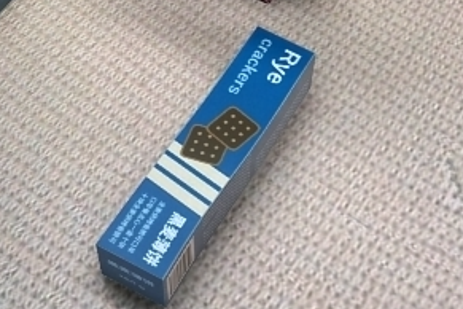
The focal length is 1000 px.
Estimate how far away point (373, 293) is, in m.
0.682
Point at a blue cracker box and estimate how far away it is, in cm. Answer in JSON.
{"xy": [185, 196], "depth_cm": 65.5}
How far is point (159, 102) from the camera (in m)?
0.749
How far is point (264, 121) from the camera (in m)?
0.696
